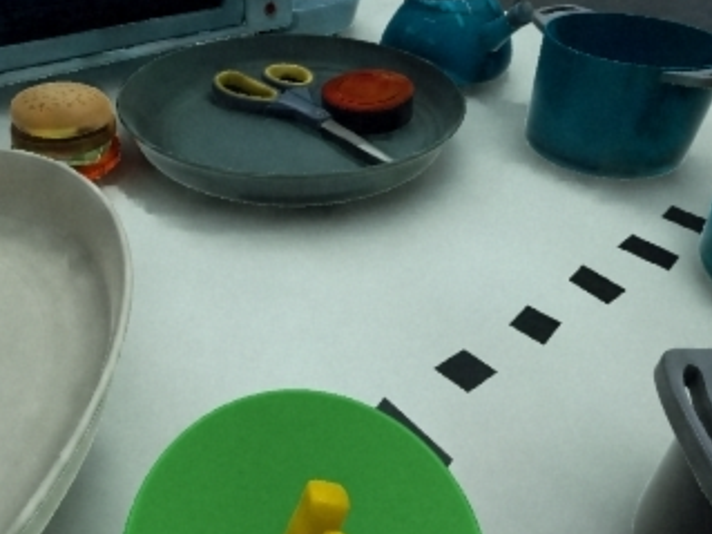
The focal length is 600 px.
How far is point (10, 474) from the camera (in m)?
0.182
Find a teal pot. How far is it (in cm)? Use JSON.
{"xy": [626, 115], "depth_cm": 37.6}
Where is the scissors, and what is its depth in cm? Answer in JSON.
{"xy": [293, 106], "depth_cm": 46.4}
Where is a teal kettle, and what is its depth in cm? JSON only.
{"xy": [478, 23], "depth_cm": 50.8}
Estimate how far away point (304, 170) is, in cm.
40.4
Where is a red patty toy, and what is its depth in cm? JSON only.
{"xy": [356, 97], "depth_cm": 45.4}
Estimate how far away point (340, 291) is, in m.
0.312
